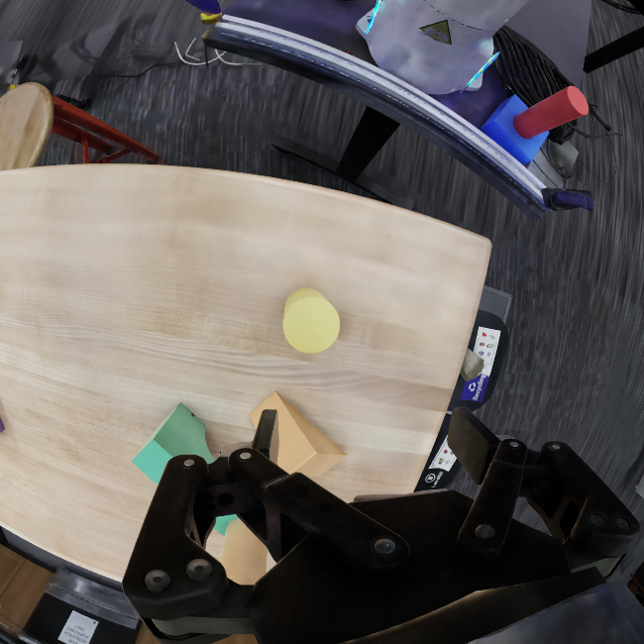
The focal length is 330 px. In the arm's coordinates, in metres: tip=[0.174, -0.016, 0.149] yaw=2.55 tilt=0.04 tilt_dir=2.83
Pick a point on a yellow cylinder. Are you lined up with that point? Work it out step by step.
Yellow cylinder: pixel (310, 330)
Where the gripper would land: (332, 347)
Error right in the image ≈ -0.024 m
Error up in the image ≈ 0.031 m
Image right, in the arm's axes = (cos(yaw), sin(yaw)) = (cos(2.55), sin(2.55)) = (-0.830, 0.558)
Image up, in the arm's axes = (-sin(yaw), cos(yaw)) = (-0.558, -0.830)
Move = error right × image right + error up × image up = -0.024 × (-0.830, 0.558) + 0.031 × (-0.558, -0.830) = (0.003, -0.039) m
Target = tip + move = (0.174, -0.016) + (0.003, -0.039) = (0.177, -0.055) m
Distance to move = √(0.003² + (-0.039)²) = 0.039 m
Lined up (within 0.02 m)? 0.039 ≥ 0.02, so no
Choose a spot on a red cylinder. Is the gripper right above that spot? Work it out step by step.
Red cylinder: pixel (551, 110)
Where the gripper would land: (332, 347)
Error right in the image ≈ 0.254 m
Error up in the image ≈ 0.284 m
Image right, in the arm's axes = (cos(yaw), sin(yaw)) = (cos(2.55), sin(2.55)) = (-0.830, 0.558)
Image up, in the arm's axes = (-sin(yaw), cos(yaw)) = (-0.558, -0.830)
Move = error right × image right + error up × image up = 0.254 × (-0.830, 0.558) + 0.284 × (-0.558, -0.830) = (-0.369, -0.094) m
Target = tip + move = (0.174, -0.016) + (-0.369, -0.094) = (-0.195, -0.110) m
Distance to move = √((-0.369)² + (-0.094)²) = 0.381 m
Lined up (within 0.02 m)? 0.381 ≥ 0.02, so no
